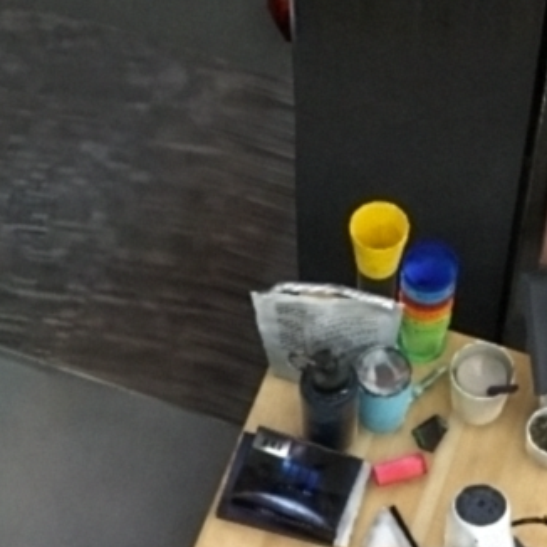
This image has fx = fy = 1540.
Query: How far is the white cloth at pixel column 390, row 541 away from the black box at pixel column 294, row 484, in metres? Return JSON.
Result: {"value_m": 0.17}
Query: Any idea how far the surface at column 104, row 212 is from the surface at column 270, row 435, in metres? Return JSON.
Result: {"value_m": 1.65}
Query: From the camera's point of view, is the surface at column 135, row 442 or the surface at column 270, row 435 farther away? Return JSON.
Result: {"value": "surface at column 135, row 442"}
